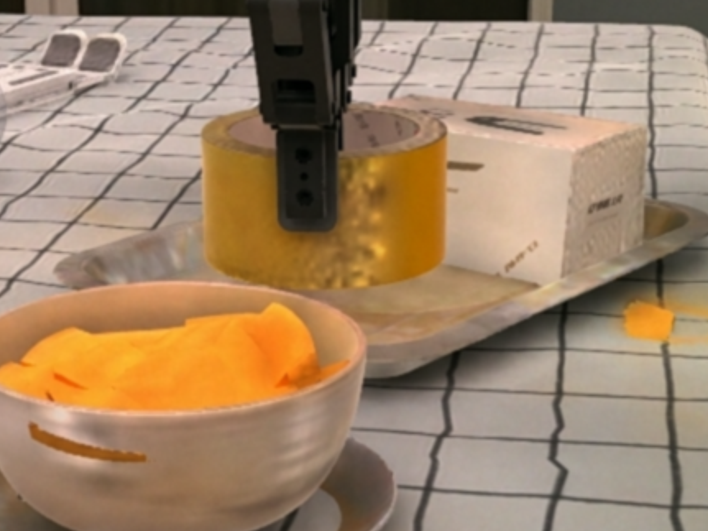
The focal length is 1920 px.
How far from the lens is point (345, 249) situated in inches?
28.33

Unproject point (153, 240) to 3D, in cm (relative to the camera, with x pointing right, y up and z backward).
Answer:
(-8.5, 1.0, -80.9)

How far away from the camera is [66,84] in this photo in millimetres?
1174

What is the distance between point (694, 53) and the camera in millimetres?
1289

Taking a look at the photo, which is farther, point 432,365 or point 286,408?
point 432,365

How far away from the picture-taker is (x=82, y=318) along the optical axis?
0.608 metres

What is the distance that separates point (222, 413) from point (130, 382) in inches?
2.25

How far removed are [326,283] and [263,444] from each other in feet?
0.683

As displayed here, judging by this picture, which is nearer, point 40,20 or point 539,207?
point 539,207

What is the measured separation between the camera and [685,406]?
67.2cm

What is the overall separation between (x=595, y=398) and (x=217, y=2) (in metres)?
1.166

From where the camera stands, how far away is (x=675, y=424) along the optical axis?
0.655m

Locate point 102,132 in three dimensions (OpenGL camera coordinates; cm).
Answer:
(-14.2, 7.5, -108.0)

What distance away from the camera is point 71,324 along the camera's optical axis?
606 millimetres

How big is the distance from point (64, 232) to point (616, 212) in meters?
0.251

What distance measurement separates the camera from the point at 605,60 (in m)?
1.280

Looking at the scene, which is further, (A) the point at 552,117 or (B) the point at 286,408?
(A) the point at 552,117
